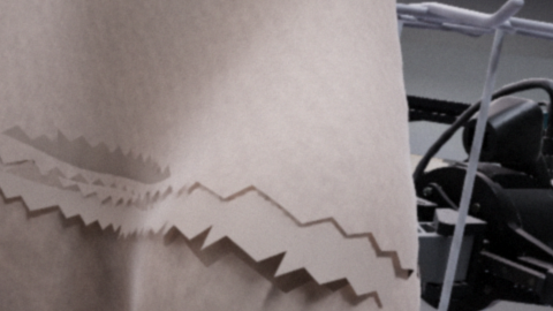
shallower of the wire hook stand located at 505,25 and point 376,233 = point 376,233
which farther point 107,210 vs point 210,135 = point 107,210
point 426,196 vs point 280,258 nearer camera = point 280,258
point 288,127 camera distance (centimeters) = 10.2
